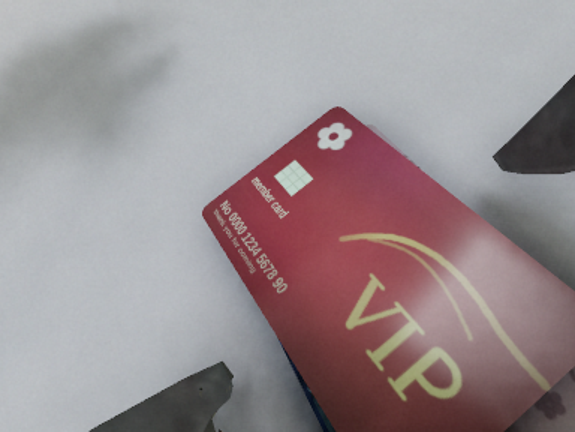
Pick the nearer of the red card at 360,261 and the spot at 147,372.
red card at 360,261
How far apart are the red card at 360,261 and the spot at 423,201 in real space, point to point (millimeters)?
22
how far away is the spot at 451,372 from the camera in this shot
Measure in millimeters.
63
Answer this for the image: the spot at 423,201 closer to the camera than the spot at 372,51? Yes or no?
Yes
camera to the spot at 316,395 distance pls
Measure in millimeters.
70
